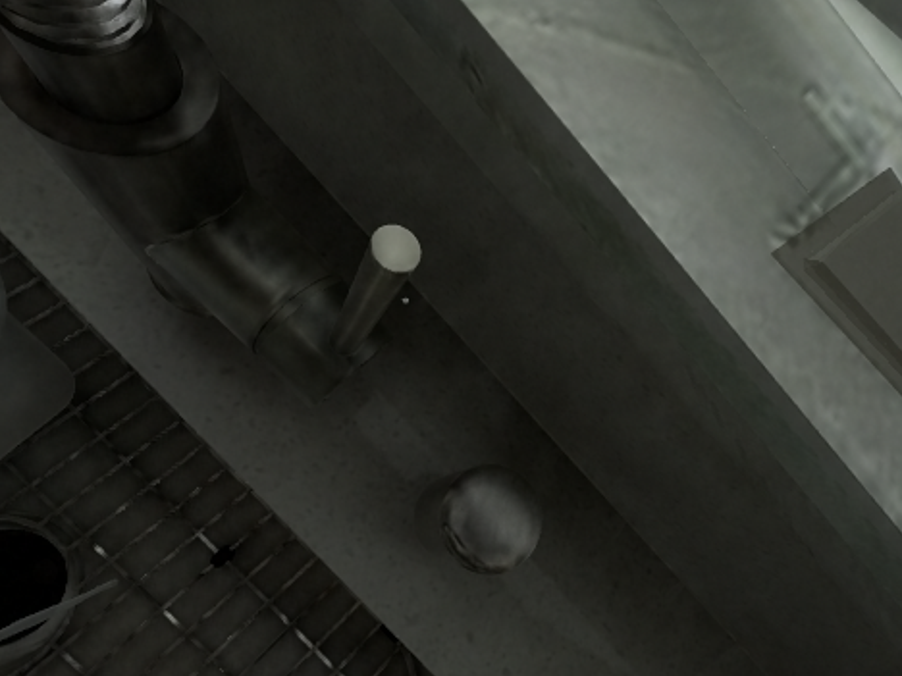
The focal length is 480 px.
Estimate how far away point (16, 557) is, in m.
0.42
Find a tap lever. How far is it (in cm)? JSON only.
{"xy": [353, 316], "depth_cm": 12.6}
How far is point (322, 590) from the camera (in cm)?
42.5
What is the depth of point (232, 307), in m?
0.16
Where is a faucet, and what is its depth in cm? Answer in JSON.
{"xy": [133, 85], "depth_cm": 11.0}
